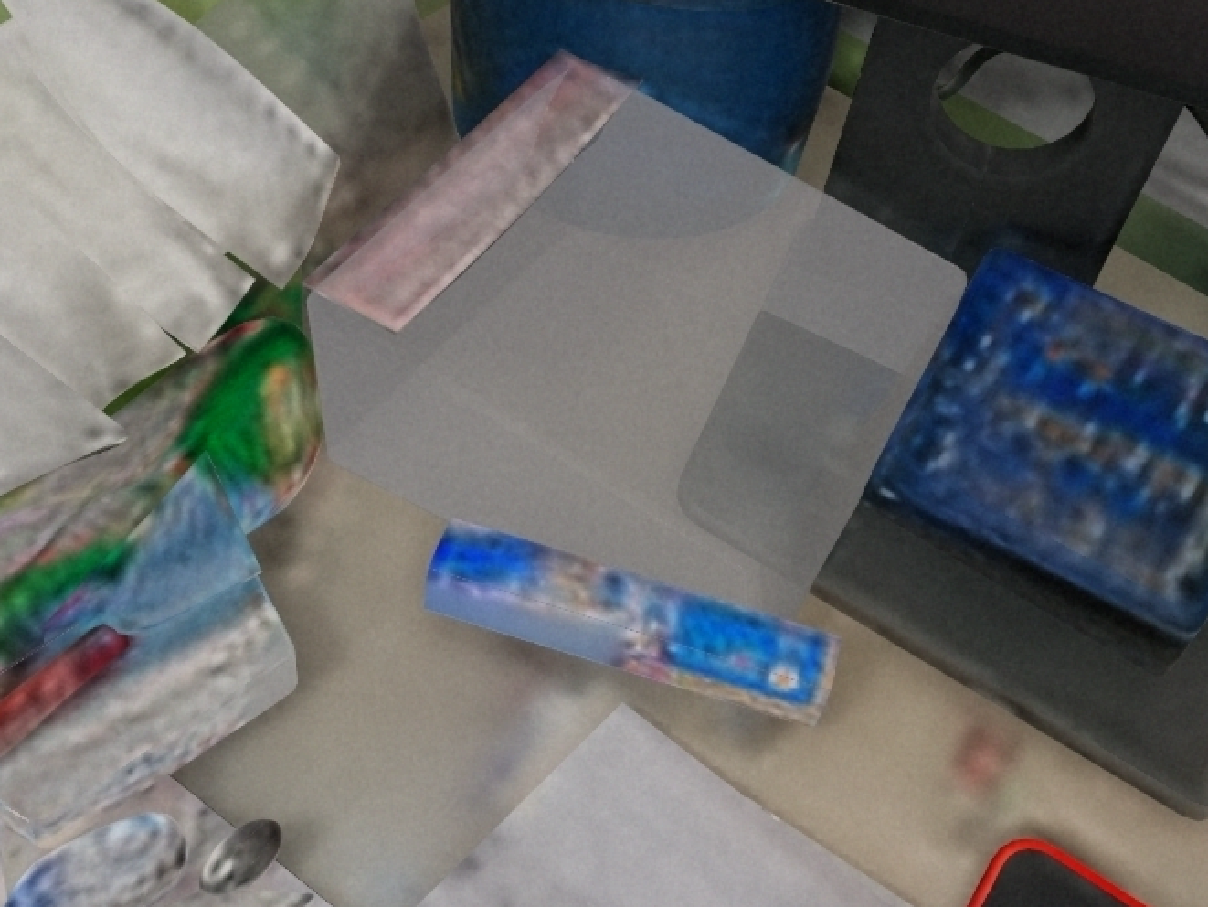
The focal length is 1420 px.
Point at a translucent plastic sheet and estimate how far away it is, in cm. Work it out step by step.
Position in the image: (525, 278)
Opposite edges: (377, 213), (873, 468)
Apparent span = sqrt((873 - 377)^2 + (468 - 213)^2) = 558 px
True span ≈ 15.5 cm
Distance from the camera = focal length * true span / apparent span = 1420 * 15.5 / 558 = 39.4 cm
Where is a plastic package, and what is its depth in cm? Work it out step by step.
Position in the image: (207, 620)
Opposite edges: (58, 609), (196, 756)
Apparent span = sqrt((196 - 58)^2 + (756 - 609)^2) = 202 px
True span ≈ 5.1 cm
Distance from the camera = focal length * true span / apparent span = 1420 * 5.1 / 202 = 35.9 cm
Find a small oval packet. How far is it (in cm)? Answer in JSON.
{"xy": [139, 867], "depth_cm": 31.0}
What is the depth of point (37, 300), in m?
0.339
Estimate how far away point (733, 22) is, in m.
0.441
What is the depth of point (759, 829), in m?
0.360
